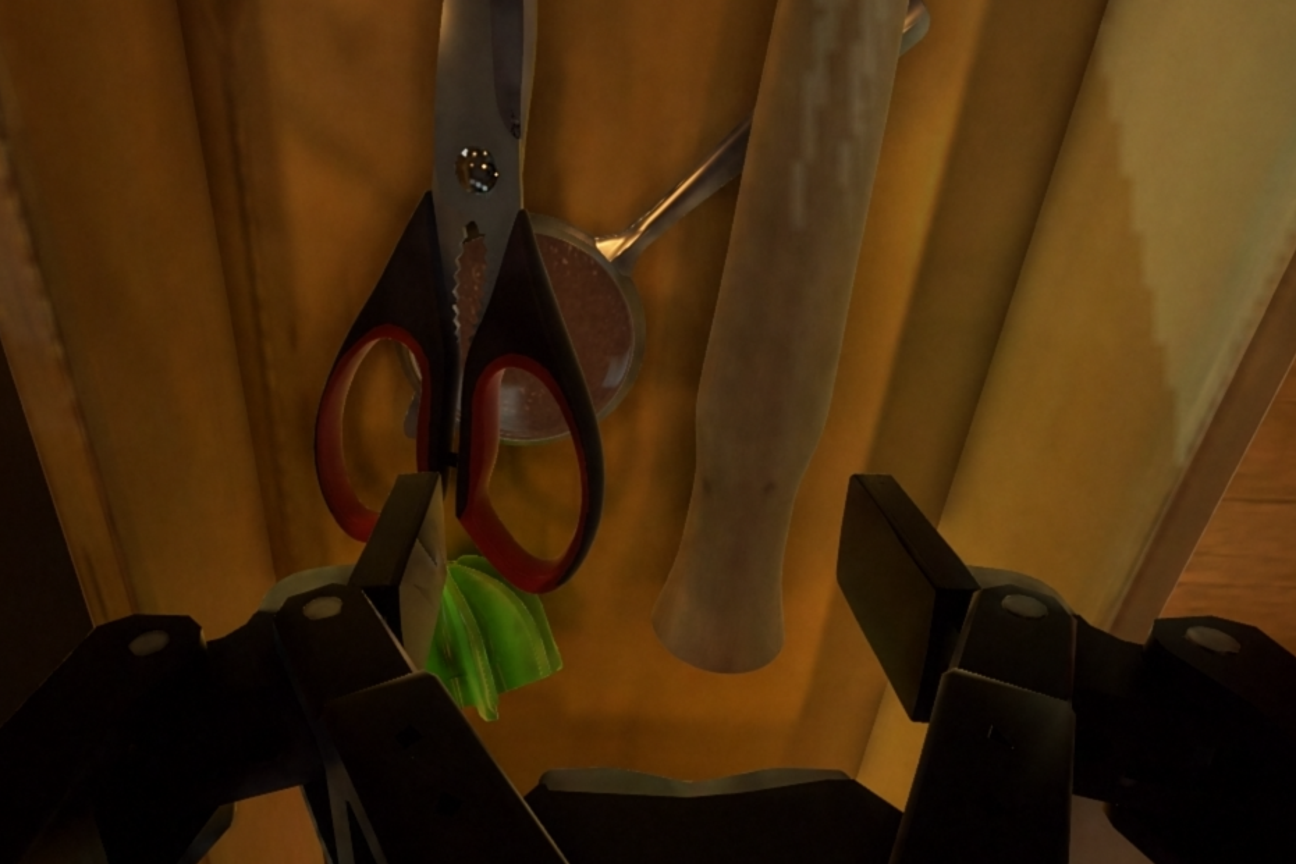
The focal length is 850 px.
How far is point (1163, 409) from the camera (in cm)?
19.7
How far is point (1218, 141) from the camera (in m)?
0.18
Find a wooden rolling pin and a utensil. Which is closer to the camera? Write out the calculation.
Wooden rolling pin: pixel (737, 437), depth ≈ 24.2 cm
Utensil: pixel (494, 67), depth ≈ 20.2 cm
Compare the depths: 20.2 < 24.2
Closer: utensil
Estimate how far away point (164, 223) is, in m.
0.22
